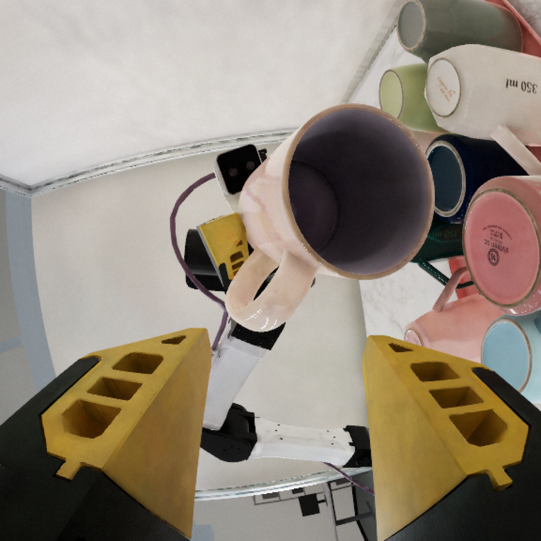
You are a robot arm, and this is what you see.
fingertip closer (pixel (334, 270) or the pale peach mug located at (329, 197)): pixel (334, 270)
the white mug located at (459, 93) depth along approach from the fingertips: 139mm
the white mug located at (459, 93) L-R distance from jaws: right by 112mm
